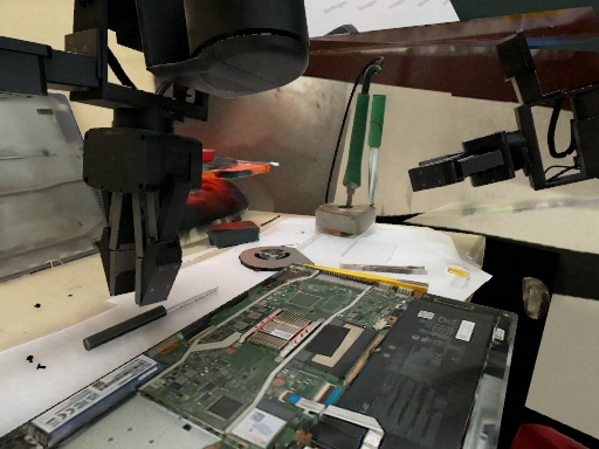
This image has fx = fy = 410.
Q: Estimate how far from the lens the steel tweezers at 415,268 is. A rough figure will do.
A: about 19 inches
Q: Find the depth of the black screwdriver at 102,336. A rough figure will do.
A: about 12 inches
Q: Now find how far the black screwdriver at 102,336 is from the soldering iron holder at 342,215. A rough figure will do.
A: about 15 inches
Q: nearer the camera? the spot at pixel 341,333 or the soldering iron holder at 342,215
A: the spot at pixel 341,333
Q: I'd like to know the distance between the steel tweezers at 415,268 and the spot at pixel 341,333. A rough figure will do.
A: about 8 inches
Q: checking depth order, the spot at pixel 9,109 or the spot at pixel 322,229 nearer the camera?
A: the spot at pixel 9,109
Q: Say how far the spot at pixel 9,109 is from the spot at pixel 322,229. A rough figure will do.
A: about 17 inches
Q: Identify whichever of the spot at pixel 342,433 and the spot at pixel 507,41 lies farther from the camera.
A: the spot at pixel 507,41
